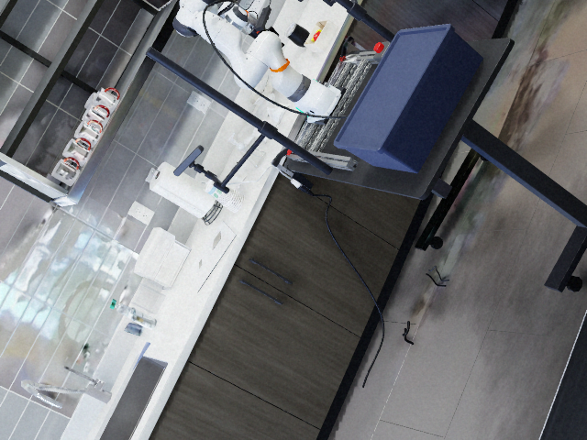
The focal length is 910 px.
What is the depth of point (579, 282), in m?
3.285
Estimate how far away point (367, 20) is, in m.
3.418
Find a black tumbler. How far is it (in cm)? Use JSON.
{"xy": [296, 38], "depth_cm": 436.2}
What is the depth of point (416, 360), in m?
3.887
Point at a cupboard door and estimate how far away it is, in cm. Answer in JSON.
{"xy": [284, 218], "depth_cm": 399.7}
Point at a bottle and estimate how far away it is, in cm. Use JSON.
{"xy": [140, 320], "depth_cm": 410.2}
